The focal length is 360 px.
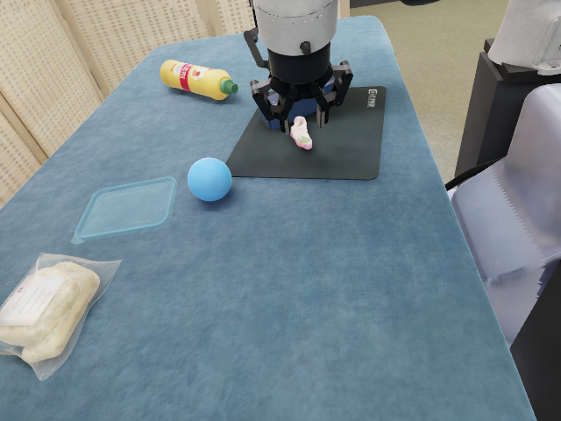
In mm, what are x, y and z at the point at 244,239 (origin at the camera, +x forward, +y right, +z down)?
(462, -46, 38)

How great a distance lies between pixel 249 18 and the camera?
129.3 centimetres

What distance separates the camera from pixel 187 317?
39.0cm

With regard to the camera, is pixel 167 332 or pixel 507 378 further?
pixel 167 332

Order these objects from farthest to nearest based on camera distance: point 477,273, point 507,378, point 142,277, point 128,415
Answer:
1. point 142,277
2. point 477,273
3. point 128,415
4. point 507,378

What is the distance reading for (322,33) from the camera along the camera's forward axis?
37.1 centimetres

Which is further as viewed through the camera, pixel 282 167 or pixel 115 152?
pixel 115 152

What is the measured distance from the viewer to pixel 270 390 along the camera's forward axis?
32.0 centimetres

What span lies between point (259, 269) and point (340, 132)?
304mm

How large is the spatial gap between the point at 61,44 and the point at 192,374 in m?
1.260

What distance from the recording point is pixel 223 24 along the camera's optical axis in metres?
1.295

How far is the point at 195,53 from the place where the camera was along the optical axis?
1.055 meters

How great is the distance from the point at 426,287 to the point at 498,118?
20.06 inches

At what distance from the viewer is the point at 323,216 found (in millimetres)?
470

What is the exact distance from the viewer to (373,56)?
0.824 metres

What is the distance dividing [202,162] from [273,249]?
164mm

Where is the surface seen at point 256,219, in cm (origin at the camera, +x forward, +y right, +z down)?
(48.6, -3.3, 1.3)
